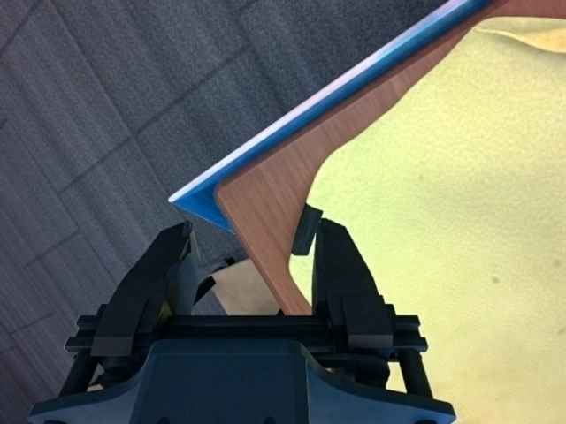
How far forward along the approach axis does the spot at [454, 172] sit relative to the gripper's fingertips? Use inches. A rough figure will do. Leave out the unit.
4
How far is the spot at [532, 141] from the end of the gripper fingers? Use inches. A rough figure will do. Leave out the unit.
8
How far off is the spot at [477, 369] from the hand's fingertips? Use inches. A rough figure will do. Leave out the unit.
10
